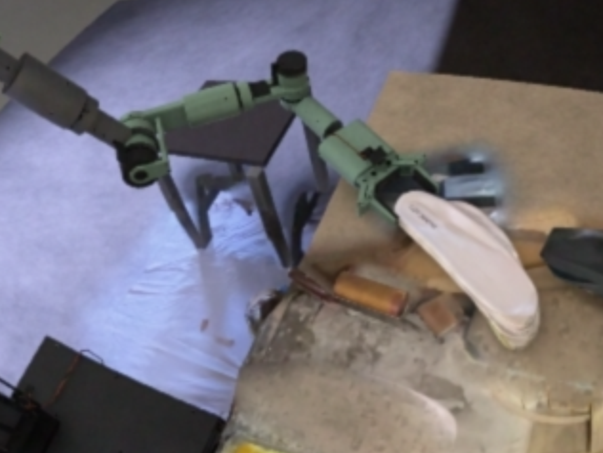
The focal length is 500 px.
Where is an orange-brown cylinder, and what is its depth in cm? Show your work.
Position in the image: (392, 302)
Endpoints: (335, 282), (408, 306)
Span in pixels = √((408 - 335)² + (306 - 282)²) = 77 px
True span ≈ 11.2 cm
Depth = focal length · true span / span in pixels = 500 · 11.2 / 77 = 72.7 cm
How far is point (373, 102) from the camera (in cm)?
211.4
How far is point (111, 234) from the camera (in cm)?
191.1
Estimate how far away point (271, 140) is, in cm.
140.0
